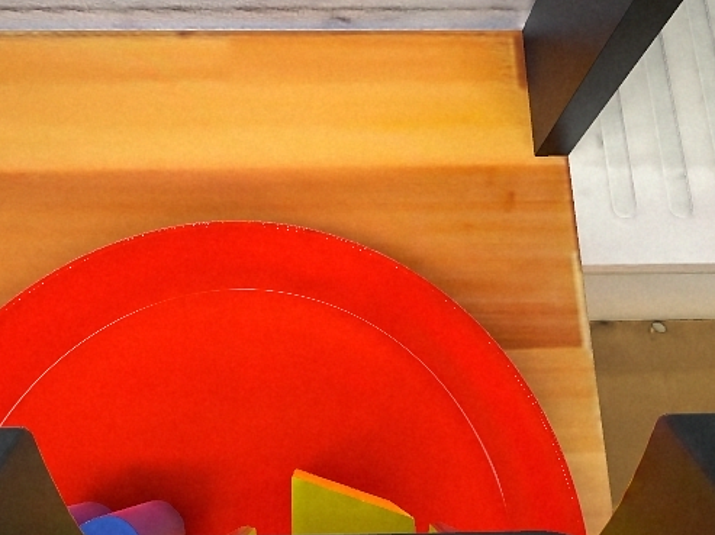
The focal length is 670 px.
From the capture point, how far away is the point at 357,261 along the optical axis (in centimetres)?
19.0

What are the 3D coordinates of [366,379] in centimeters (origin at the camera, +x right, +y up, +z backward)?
(0.2, -3.3, -19.7)

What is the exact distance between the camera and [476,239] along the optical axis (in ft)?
0.694

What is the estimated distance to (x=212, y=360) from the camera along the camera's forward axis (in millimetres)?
196

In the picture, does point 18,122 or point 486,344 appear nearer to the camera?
point 486,344

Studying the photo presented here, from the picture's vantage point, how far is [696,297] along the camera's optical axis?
0.269 m

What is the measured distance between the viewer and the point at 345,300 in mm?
202

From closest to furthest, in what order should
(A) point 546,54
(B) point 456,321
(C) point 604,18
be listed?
(C) point 604,18, (B) point 456,321, (A) point 546,54

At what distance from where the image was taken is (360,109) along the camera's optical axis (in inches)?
8.72

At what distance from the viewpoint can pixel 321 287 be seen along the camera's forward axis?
202 millimetres

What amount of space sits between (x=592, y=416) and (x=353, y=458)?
7.1 centimetres

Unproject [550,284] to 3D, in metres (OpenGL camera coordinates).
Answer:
(0.060, -0.005, -0.209)

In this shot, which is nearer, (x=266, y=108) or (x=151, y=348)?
(x=151, y=348)

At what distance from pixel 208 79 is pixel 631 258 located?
150mm

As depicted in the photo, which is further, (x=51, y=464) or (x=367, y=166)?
(x=367, y=166)

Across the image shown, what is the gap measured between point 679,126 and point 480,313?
0.095 m

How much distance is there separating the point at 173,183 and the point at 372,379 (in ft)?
0.290

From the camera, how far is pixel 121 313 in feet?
0.651

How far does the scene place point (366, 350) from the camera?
200mm

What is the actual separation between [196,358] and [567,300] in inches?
4.48

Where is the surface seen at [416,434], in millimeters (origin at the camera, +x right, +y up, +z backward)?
(17, -48, -194)

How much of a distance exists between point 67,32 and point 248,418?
0.477 feet

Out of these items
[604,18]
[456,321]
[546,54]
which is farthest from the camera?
[546,54]
